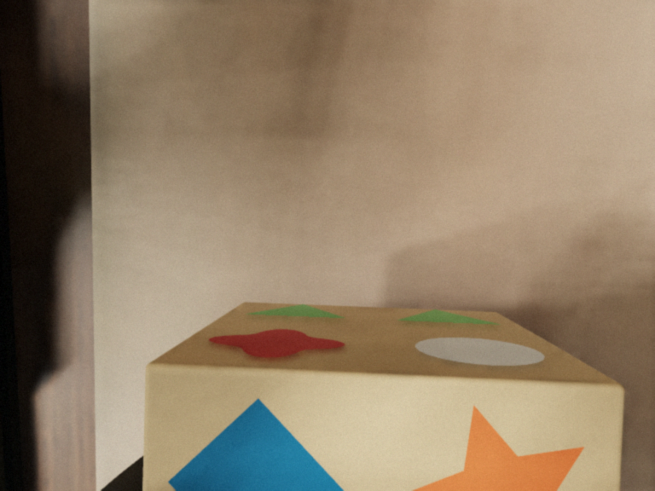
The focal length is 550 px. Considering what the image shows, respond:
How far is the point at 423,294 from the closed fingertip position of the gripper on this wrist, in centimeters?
5.5

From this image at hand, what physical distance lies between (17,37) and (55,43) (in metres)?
0.018

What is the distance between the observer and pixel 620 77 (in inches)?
5.39

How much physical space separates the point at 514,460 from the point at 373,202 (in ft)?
0.305

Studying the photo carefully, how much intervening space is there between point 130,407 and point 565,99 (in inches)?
5.47

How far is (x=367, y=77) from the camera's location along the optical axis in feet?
0.464

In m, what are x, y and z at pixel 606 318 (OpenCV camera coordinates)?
(0.070, 0.018, 0.139)

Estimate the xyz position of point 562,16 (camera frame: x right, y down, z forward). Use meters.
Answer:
(0.059, -0.057, 0.138)

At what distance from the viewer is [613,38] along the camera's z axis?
0.449 feet

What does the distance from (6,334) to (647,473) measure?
0.253 m

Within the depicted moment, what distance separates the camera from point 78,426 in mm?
256

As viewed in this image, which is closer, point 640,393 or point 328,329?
point 328,329

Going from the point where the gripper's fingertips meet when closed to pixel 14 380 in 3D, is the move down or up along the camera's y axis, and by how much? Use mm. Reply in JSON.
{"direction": "down", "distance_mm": 28}

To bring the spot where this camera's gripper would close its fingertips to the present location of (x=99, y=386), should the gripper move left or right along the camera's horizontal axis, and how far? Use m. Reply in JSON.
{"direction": "left", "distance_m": 0.068}

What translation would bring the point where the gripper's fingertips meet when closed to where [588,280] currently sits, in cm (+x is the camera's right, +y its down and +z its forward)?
(5.9, -2.6, 4.4)

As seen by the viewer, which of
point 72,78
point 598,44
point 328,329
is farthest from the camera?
point 72,78

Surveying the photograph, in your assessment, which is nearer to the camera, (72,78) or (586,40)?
(586,40)

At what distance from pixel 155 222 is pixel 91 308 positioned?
0.130m

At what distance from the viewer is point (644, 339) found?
138 mm

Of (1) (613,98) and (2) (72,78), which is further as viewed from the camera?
(2) (72,78)

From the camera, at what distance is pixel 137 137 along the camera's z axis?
0.146 metres

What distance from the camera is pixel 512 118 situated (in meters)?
0.139

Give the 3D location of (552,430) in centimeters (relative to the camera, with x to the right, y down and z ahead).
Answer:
(2.3, 1.9, 5.5)

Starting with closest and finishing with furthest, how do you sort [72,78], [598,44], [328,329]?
[328,329]
[598,44]
[72,78]

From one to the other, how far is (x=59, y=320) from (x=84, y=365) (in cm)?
2.4

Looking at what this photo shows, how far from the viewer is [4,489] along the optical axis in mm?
244

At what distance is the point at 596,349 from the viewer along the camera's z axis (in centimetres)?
13.9
